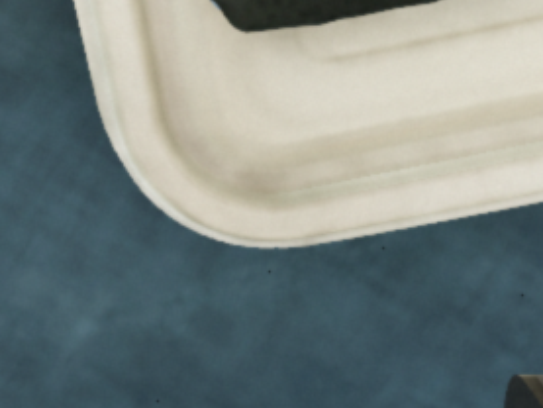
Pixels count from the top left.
How far off is the surface at [353, 226] from whoever took this picture, in cm?

25.9

Along the viewing direction, how far away is the surface at [393, 65], in cm?

25.0

The surface at [469, 104] is how far from the surface at [246, 69], in cm?

3.9

Where along the depth axis is the surface at [246, 69], counting from the camera, in cm?

24.7

Camera-to-surface at [146, 4] range, in cm?

24.8

